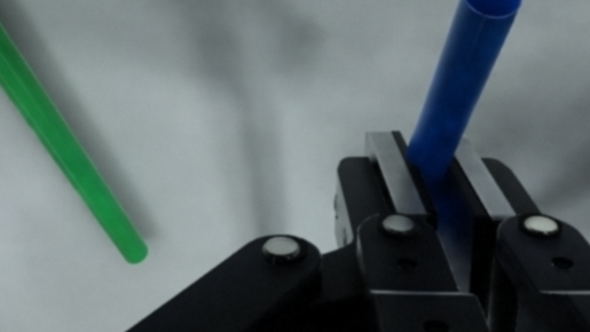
[request] Need to align with the green stick near 24,87: what's my horizontal and vertical correction? Reply in plain English.
[reply] The planar move that aligns the end effector with the green stick near 24,87 is 85 mm left and 9 mm up.
[request] Determine if the end effector, advanced 50 mm along its pointing direction, would still be short of the green stick near 24,87. Write 1 for yes and 0 for no.
[reply] 0
